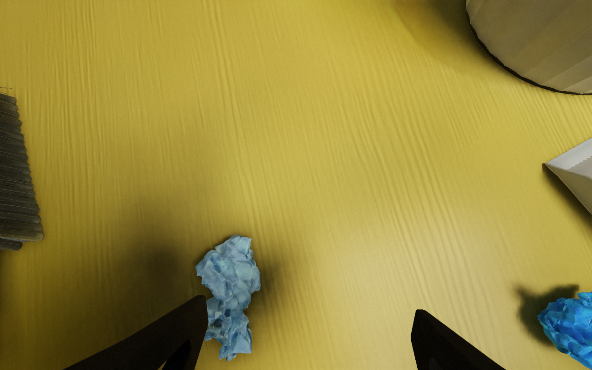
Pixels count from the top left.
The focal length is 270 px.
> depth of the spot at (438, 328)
0.08 meters.
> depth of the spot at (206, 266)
0.19 meters.
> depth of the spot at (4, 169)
0.22 meters.
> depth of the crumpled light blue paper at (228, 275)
0.19 meters.
